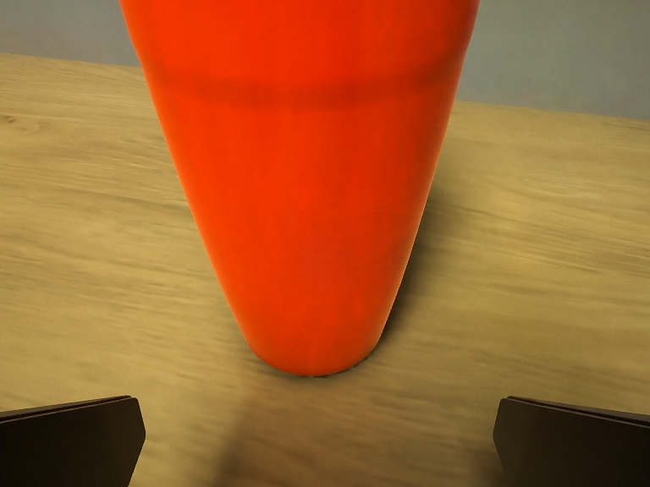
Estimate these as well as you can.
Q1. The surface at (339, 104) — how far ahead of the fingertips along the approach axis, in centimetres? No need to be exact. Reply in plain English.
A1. It's 2 centimeters.

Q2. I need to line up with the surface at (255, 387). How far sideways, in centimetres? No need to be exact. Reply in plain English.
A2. 2 centimeters left, more or less.

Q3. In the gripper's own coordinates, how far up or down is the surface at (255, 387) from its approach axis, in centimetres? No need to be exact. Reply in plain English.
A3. The TCP, moving up or down in the gripper's frame to center on the surface at (255, 387), needs to go 4 centimeters down.

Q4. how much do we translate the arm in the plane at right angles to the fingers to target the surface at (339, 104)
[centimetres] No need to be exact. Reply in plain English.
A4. Needs 0 centimeters right and 6 centimeters up to point at the surface at (339, 104).

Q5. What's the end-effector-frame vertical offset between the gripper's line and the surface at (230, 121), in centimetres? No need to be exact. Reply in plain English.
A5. I'd say 6 centimeters up.

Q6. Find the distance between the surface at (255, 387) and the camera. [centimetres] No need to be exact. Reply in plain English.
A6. I'd estimate 17 centimeters.

